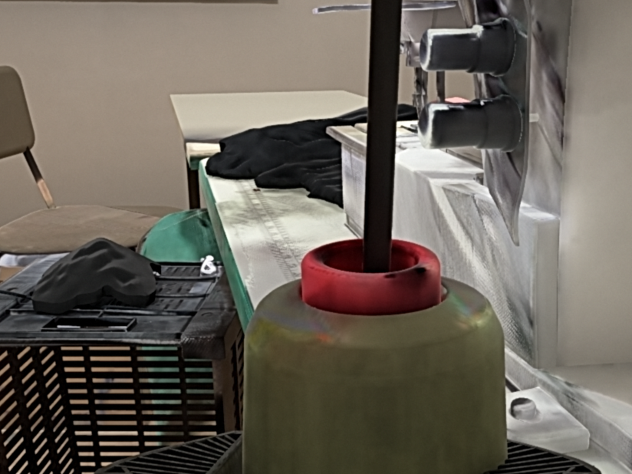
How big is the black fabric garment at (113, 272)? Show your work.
Physical size ≈ 16.0 cm
Edges: (39, 279), (160, 268)
Size in the image = √((160 - 39)² + (279 - 268)²) = 121 px
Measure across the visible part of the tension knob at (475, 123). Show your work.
Physical size ≈ 4.7 cm
Edges: (418, 123), (522, 123)
Size in the image = 522 - 418 = 104 px
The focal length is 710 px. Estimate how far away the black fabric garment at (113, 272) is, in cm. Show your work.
Depth = focal length × physical size / size in the image = 710 × 16.0 / 121 = 93.9 cm
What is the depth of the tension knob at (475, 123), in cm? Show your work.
Depth = focal length × physical size / size in the image = 710 × 4.7 / 104 = 32.1 cm
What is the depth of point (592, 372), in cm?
36.8
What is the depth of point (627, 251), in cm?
36.4
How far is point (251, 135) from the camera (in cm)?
94.4
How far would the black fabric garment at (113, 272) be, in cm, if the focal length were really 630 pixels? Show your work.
Depth = focal length × physical size / size in the image = 630 × 16.0 / 121 = 83.3 cm
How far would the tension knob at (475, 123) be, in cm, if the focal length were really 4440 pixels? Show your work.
Depth = focal length × physical size / size in the image = 4440 × 4.7 / 104 = 200.7 cm
